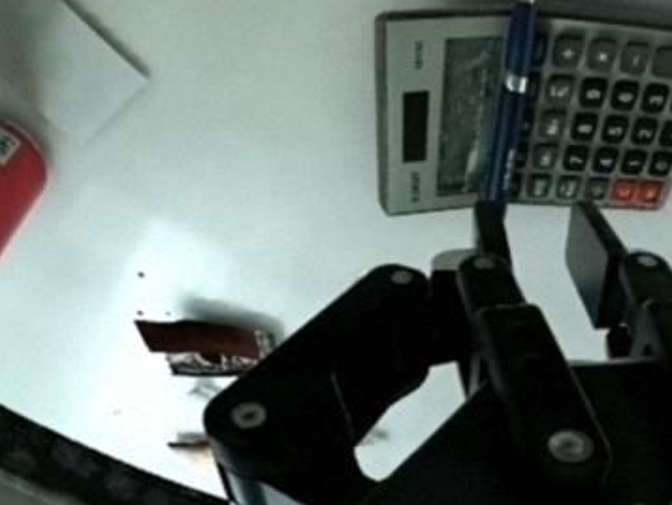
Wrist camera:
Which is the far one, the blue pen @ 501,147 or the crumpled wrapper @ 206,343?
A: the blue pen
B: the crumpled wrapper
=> B
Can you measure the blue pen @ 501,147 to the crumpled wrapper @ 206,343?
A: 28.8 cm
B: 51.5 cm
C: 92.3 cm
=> A
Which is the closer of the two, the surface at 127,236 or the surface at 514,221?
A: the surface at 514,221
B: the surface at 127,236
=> A
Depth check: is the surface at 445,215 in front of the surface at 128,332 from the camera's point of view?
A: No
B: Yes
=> B
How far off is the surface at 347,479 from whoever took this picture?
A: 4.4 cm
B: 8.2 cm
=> B
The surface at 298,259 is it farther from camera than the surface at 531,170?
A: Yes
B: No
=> A
